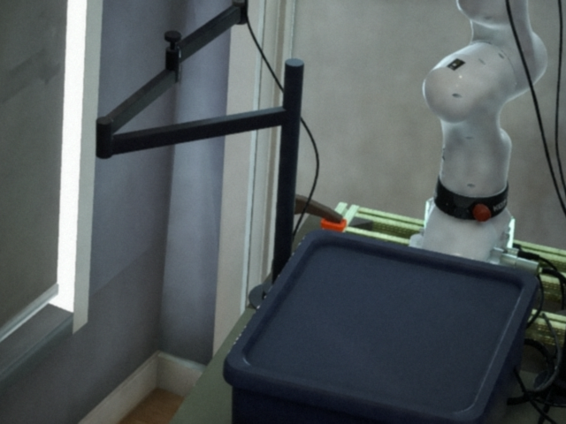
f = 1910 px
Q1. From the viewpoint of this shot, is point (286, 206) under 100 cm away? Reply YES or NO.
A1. NO

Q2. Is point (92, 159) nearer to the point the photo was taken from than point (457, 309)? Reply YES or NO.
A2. NO

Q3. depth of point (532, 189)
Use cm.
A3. 371 cm

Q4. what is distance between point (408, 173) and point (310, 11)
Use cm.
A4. 38 cm

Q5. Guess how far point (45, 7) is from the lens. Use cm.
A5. 325 cm

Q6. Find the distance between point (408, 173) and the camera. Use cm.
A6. 379 cm

